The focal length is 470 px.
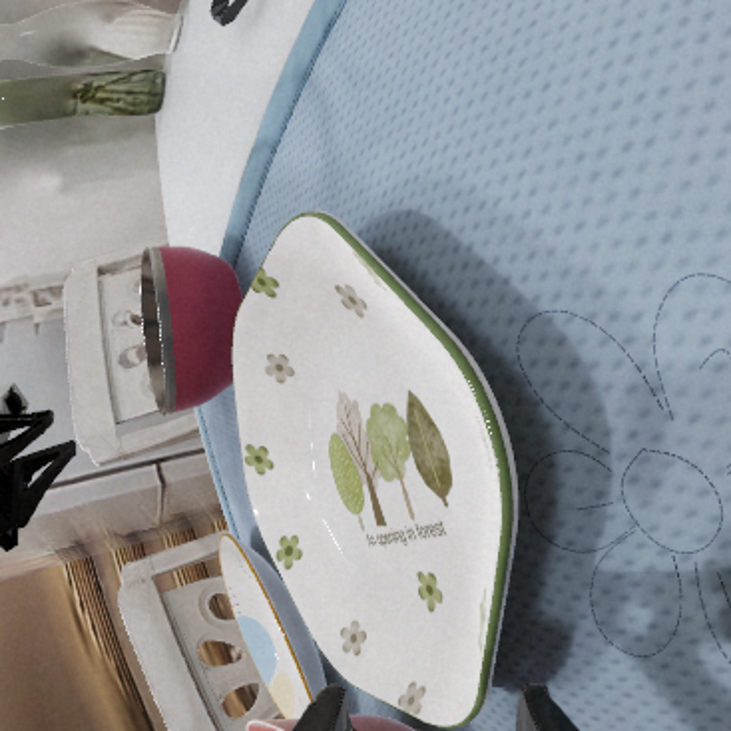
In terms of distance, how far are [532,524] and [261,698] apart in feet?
1.801

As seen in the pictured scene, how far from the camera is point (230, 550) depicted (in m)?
0.386

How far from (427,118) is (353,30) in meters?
0.077

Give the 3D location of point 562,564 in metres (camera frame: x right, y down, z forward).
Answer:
(0.055, 0.055, 0.114)

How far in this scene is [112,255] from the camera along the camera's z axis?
0.717 metres

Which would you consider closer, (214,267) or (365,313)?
(365,313)

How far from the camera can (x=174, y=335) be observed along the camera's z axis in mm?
265

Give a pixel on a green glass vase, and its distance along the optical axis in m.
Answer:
(118, 96), 0.616 m

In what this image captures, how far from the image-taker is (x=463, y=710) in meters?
0.110

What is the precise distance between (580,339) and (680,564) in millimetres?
60

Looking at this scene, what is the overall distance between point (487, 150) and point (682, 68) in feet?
0.199

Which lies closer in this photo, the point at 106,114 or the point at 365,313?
the point at 365,313

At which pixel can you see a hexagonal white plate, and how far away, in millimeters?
[349,381], 193 millimeters

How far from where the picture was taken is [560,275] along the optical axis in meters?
0.108

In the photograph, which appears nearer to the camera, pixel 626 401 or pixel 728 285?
pixel 728 285

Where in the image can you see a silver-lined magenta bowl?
(184, 367)

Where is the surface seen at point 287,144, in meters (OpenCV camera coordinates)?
(-0.044, -0.120, 0.234)

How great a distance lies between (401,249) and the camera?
0.162m

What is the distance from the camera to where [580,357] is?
4.15 inches

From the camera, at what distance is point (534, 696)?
0.067m

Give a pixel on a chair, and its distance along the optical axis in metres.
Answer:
(108, 407), 0.587 metres
